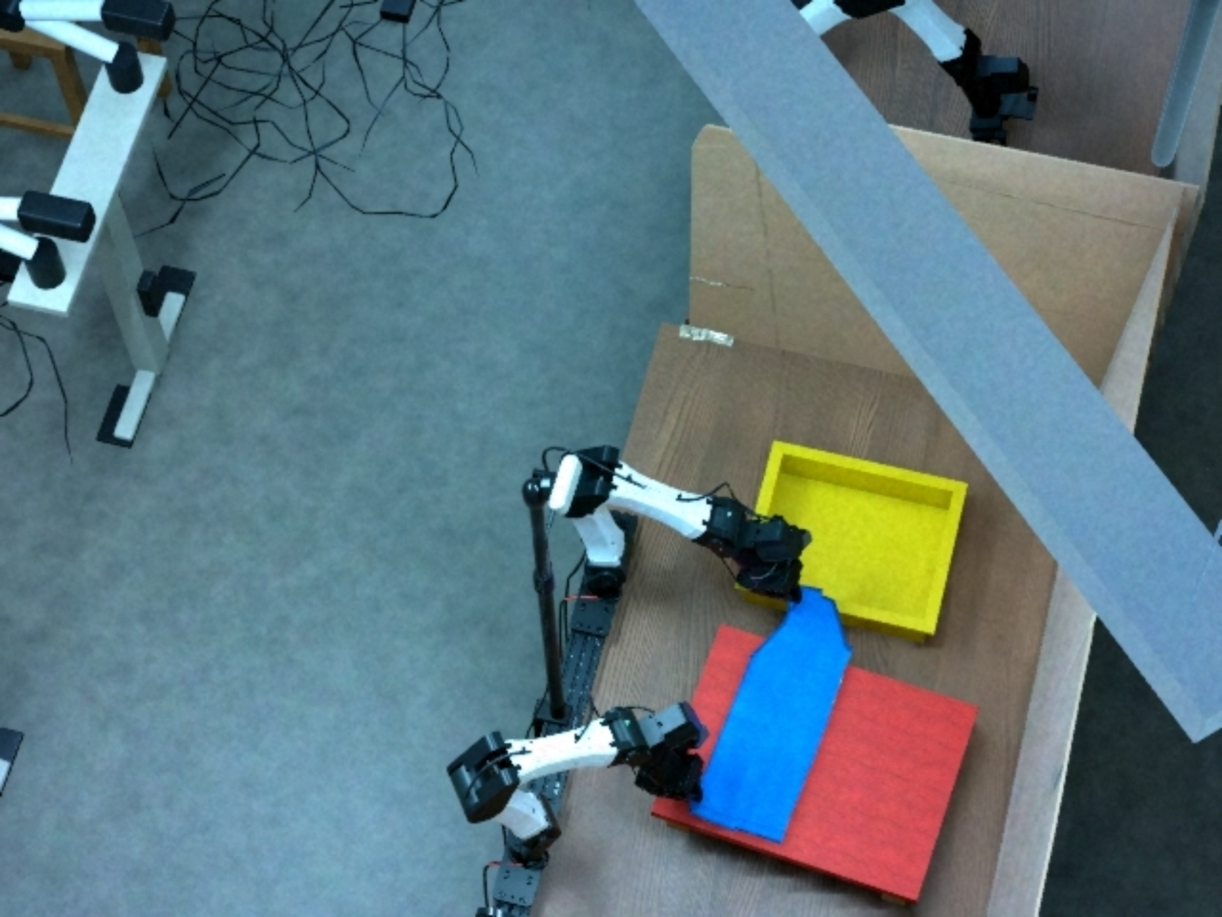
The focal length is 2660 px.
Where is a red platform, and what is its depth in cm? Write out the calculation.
Location: (858, 828)
Endpoints: (782, 859), (847, 665)
Size in the image = sqrt((847 - 782)^2 + (859 - 665)^2) = 205 px
True size: about 36.1 cm
Depth = focal length * true size / size in the image = 2660 * 36.1 / 205 = 468.4 cm
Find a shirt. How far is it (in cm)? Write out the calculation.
Location: (758, 742)
Endpoints: (735, 693), (824, 728)
Size in the image = sqrt((824 - 735)^2 + (728 - 693)^2) = 96 px
True size: about 16.1 cm
Depth = focal length * true size / size in the image = 2660 * 16.1 / 96 = 446.1 cm
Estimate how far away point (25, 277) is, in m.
5.030
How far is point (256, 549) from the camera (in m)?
5.580
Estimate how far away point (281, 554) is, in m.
5.573
